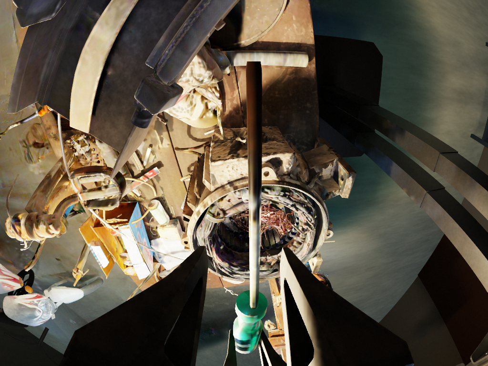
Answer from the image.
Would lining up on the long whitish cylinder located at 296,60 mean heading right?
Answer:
yep
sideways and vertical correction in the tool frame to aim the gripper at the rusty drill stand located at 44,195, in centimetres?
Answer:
The alignment correction needed for the rusty drill stand located at 44,195 in the gripper frame is 34 cm to the left and 6 cm down.
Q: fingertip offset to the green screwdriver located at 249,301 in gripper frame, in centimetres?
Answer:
0 cm to the right, 7 cm down and 2 cm forward to reach the green screwdriver located at 249,301.
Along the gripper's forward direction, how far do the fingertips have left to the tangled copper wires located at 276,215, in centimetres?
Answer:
28 cm ahead.
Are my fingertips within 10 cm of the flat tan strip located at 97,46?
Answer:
nope
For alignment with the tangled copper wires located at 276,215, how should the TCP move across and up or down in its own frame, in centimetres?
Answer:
To center the tangled copper wires located at 276,215 on the tool axis, the gripper moves 5 cm to the right and 17 cm down.
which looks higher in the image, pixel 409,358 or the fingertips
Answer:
In the image, the fingertips appear higher than pixel 409,358.
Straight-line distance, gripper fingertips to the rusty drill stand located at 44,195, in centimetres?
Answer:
The fingertips are 37 cm from the rusty drill stand located at 44,195.
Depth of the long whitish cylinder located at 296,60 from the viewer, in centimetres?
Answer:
Roughly 36 cm from the viewpoint.
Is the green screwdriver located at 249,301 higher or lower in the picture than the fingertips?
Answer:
The green screwdriver located at 249,301 is lower in the picture.
